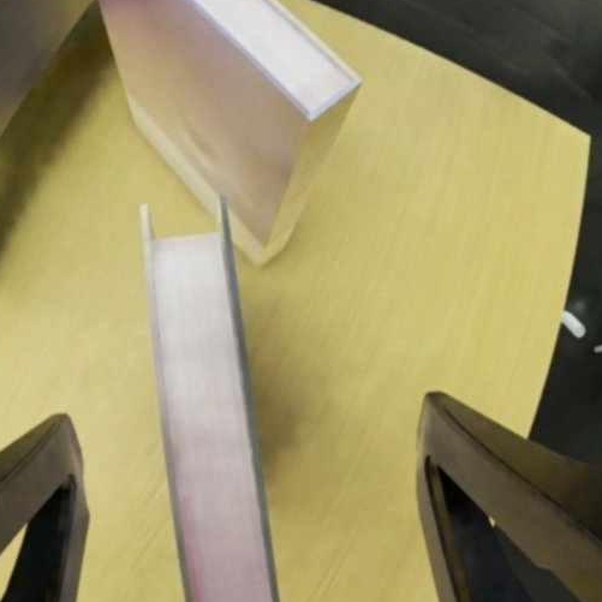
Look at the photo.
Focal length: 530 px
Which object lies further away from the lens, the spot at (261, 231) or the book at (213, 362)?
the spot at (261, 231)
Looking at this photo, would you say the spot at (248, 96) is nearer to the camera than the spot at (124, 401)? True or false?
true
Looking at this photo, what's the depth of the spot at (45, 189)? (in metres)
0.377 meters
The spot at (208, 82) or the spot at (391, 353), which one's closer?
the spot at (208, 82)
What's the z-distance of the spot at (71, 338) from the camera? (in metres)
0.365 meters
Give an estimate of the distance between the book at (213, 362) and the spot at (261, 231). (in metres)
0.170 meters
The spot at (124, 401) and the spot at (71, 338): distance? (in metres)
0.061 meters
